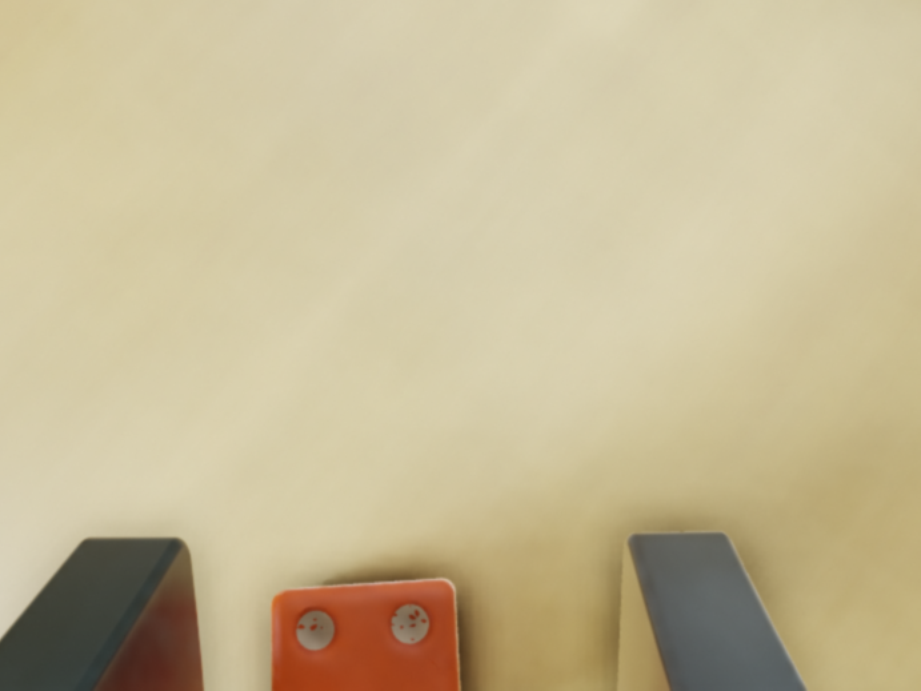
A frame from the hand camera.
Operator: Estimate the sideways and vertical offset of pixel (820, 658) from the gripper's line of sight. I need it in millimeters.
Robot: right: 36 mm; down: 11 mm
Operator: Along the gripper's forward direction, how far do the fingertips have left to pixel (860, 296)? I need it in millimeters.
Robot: approximately 32 mm
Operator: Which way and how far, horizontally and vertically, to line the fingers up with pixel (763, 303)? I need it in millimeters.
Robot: right: 33 mm; up: 18 mm
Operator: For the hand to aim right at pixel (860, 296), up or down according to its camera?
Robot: up
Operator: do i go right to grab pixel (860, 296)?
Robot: yes
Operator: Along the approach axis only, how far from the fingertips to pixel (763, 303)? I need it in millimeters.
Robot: approximately 32 mm
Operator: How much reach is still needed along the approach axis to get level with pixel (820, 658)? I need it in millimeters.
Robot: approximately 15 mm
